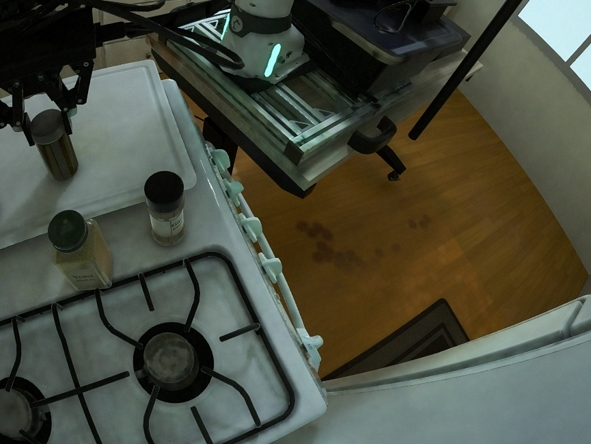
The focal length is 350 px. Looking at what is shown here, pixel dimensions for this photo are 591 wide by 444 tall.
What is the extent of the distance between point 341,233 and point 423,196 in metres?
0.669

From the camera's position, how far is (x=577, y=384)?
0.153 m

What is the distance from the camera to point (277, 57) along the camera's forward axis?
654 mm

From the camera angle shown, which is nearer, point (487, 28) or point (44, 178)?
point (44, 178)

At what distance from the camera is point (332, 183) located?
1817mm

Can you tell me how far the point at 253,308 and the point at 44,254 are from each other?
287mm

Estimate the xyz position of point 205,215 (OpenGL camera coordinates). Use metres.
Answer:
(-0.123, 0.010, -0.461)

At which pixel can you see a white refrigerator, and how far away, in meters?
(447, 360), 0.420 meters

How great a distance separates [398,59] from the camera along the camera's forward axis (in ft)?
2.095

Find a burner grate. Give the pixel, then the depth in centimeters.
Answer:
(80, 390), 28.6 centimeters

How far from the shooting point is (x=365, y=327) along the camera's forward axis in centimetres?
145.8

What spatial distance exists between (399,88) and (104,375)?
0.903 meters

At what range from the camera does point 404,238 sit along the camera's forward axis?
70.11 inches

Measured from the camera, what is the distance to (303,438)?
17.42 inches

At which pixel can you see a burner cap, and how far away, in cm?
(20, 416), 27.0 cm

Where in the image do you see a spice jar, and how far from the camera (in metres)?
(54, 152), 0.330 metres

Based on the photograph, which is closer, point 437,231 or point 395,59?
point 395,59

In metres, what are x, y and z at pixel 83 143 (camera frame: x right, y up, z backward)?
(-0.300, 0.112, -0.415)

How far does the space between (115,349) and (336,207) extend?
1463 mm

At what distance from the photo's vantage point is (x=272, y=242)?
153.6cm

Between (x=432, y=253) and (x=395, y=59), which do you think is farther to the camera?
(x=432, y=253)
